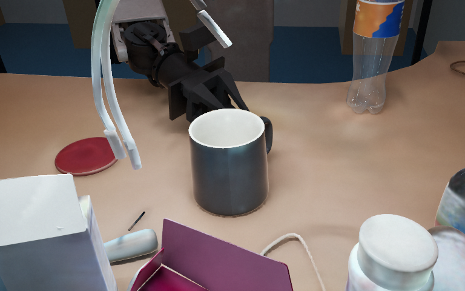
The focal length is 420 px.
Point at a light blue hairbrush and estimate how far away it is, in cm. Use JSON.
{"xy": [129, 243], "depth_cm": 43.8}
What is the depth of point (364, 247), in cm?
30.3
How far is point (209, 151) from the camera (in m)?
0.451
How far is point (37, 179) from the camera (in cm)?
29.9
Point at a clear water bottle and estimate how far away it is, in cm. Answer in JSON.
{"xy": [369, 55], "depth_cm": 62.7}
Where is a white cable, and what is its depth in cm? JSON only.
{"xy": [300, 237], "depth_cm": 45.5}
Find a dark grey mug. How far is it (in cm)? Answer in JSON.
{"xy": [228, 164], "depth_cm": 45.6}
